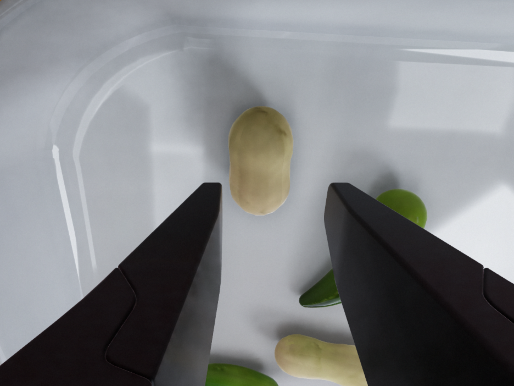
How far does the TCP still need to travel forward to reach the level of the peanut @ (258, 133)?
1.2 cm
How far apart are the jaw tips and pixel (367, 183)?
4.4 cm
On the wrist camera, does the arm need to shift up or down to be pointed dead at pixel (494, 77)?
up
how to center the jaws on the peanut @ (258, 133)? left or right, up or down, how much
left by 0.3 cm, up by 1.2 cm
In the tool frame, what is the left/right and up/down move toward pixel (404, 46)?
right by 3.4 cm, up by 2.9 cm
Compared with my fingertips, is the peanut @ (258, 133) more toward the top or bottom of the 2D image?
top
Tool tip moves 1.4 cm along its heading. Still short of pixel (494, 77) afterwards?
yes
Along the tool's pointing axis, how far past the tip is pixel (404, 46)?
2.7 cm
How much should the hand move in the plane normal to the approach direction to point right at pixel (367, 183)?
right by 3.2 cm, down by 1.2 cm
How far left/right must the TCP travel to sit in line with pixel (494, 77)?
right by 6.0 cm
